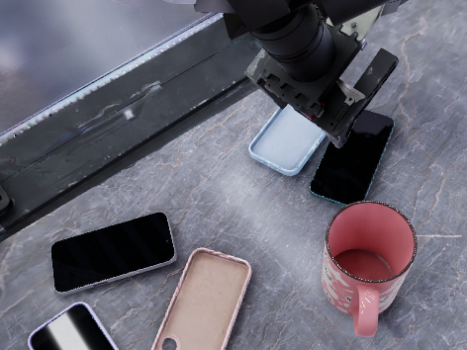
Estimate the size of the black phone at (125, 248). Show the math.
Physical size ≈ 14.7 cm
Edges: (52, 270), (172, 235)
Apparent size = √((172 − 52)² + (270 − 235)²) = 125 px
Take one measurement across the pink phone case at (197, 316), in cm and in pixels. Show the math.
Physical size ≈ 7.6 cm
Edges: (169, 306), (232, 329)
Apparent size = √((232 − 169)² + (329 − 306)²) = 67 px
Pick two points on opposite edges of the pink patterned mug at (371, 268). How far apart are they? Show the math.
Physical size ≈ 8.7 cm
Edges: (324, 245), (401, 283)
Apparent size = √((401 − 324)² + (283 − 245)²) = 86 px
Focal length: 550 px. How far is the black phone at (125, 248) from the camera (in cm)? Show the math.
Depth = focal length × physical size / apparent size = 550 × 14.7 / 125 = 64.7 cm
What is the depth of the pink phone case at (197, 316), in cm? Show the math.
Depth = focal length × physical size / apparent size = 550 × 7.6 / 67 = 62.4 cm
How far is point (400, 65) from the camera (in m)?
0.794
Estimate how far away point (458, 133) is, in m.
0.732
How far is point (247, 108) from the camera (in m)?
0.770
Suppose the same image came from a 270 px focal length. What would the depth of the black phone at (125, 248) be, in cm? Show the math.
Depth = focal length × physical size / apparent size = 270 × 14.7 / 125 = 31.8 cm
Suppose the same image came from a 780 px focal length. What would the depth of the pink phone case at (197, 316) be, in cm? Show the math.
Depth = focal length × physical size / apparent size = 780 × 7.6 / 67 = 88.5 cm
